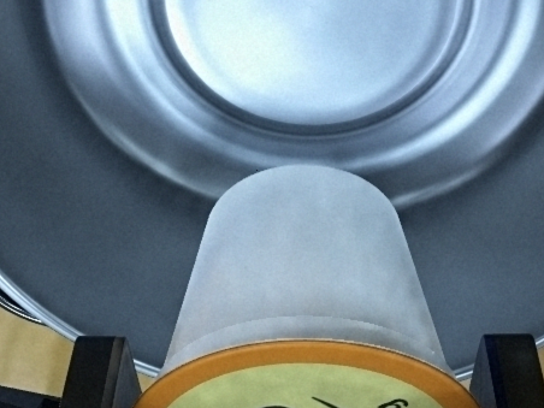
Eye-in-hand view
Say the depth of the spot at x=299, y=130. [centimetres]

19.0cm

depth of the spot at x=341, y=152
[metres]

0.195m

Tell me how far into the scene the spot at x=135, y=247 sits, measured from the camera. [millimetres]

180mm

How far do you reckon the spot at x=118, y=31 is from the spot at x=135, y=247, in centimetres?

4.6cm

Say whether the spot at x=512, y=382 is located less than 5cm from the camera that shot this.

no

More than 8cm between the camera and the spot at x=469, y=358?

yes

